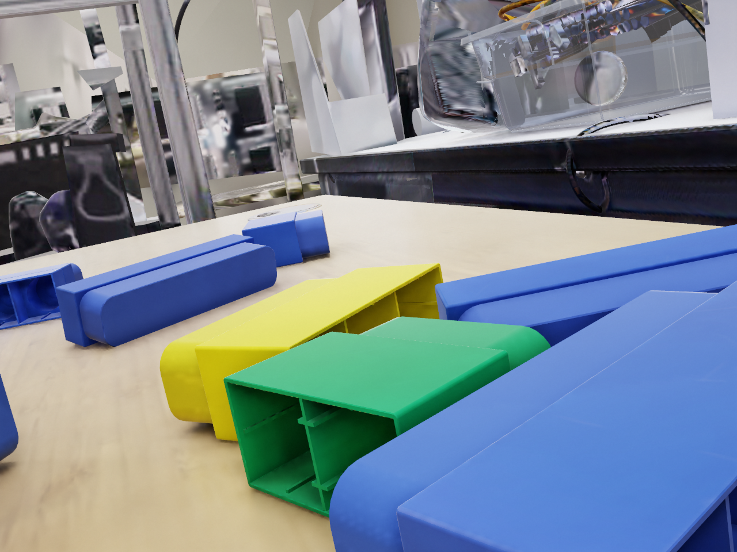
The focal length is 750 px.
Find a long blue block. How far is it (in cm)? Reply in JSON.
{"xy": [143, 298], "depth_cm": 39.8}
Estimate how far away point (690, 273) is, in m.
0.215
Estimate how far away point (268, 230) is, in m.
0.528
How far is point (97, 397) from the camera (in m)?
0.306
